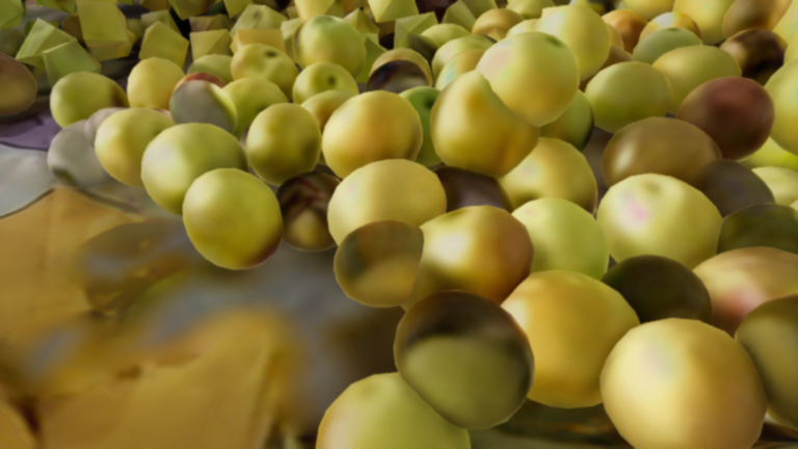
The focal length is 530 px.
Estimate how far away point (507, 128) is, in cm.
18.4
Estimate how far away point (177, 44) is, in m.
0.37
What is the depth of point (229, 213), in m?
0.19
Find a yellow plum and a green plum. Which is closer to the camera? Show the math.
Yellow plum: at (681, 393), depth ≈ 11.4 cm
Green plum: at (230, 216), depth ≈ 18.6 cm
Depths: 11.4 < 18.6
Closer to the camera: yellow plum
